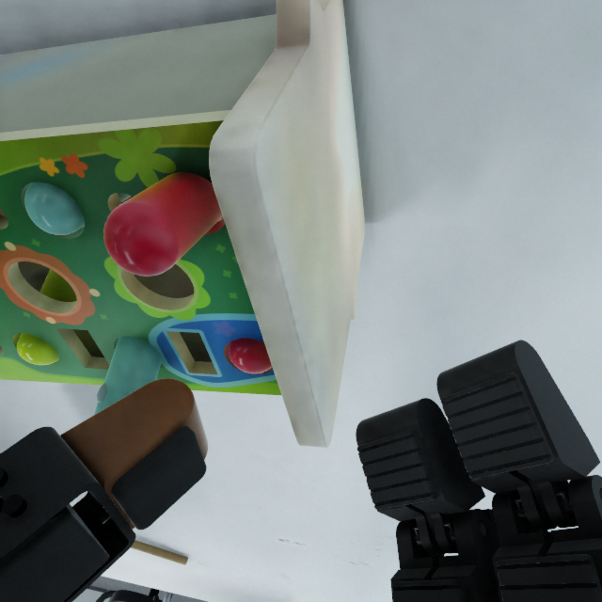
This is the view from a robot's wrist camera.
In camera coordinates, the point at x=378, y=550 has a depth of 59 centimeters.
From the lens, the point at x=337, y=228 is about 18 centimeters away.
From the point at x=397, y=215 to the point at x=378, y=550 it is 48 centimeters.
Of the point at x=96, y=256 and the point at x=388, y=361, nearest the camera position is the point at x=96, y=256.
